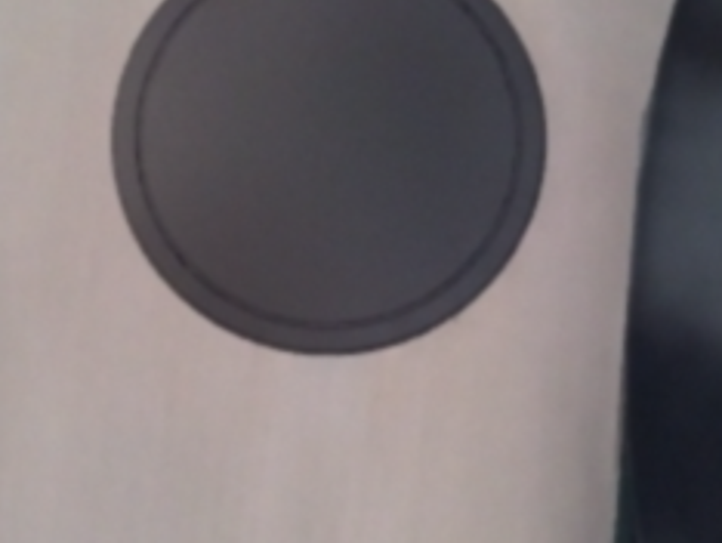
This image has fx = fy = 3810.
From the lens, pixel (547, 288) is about 43.5 centimeters away.
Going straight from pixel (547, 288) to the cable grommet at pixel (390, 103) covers 2.8 centimeters.
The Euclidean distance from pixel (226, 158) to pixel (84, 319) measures 2.4 centimeters.
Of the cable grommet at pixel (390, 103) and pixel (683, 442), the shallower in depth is pixel (683, 442).
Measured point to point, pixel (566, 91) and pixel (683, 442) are 23.3 centimeters apart.
